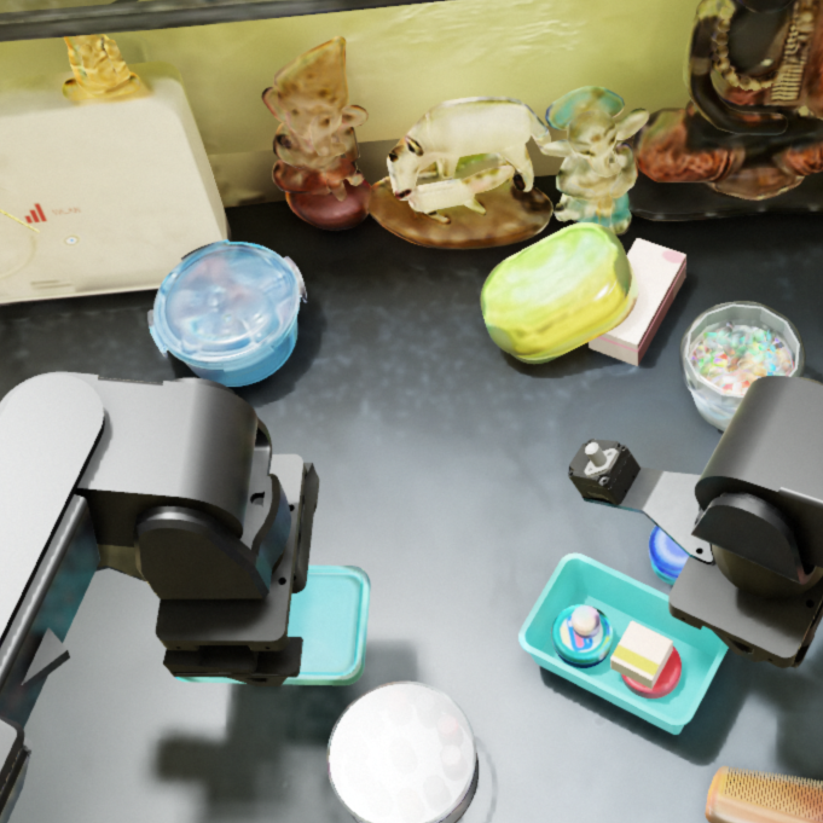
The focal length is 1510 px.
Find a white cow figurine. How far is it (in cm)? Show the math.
Position in the image: (452, 166)
Edges: (460, 98), (460, 248)
Span in the image = 248 − 98 = 150 px
Actual span ≈ 10.8 cm
Distance from the camera = focal length × actual span ÷ span in the image = 1510 × 10.8 ÷ 150 = 108.7 cm
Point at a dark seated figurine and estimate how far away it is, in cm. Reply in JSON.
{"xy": [759, 24], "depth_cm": 94.2}
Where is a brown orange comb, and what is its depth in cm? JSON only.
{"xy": [731, 816], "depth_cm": 82.6}
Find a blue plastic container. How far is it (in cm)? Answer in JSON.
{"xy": [220, 279], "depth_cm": 102.1}
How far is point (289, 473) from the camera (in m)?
0.77
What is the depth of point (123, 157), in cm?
98.7
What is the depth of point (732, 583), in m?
0.73
